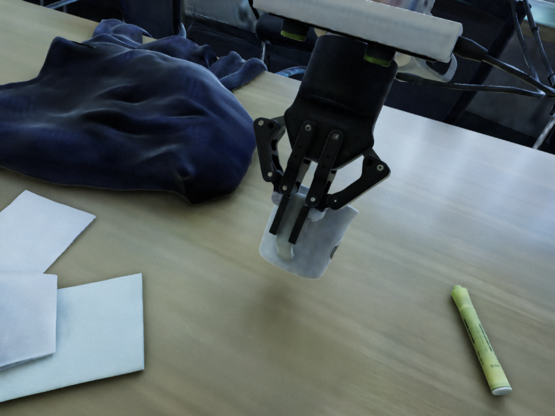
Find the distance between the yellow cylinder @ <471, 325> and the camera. approximately 41.4 centimeters
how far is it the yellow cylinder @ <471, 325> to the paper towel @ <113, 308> approximately 39.9 centimeters
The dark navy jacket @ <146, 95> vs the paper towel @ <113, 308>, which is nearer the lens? the paper towel
